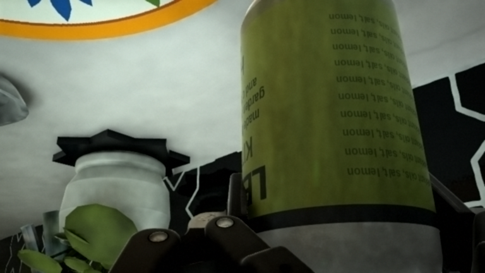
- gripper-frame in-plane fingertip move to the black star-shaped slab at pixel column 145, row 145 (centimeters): 13.8 left and 7.2 down
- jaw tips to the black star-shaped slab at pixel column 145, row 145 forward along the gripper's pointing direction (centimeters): 26.2
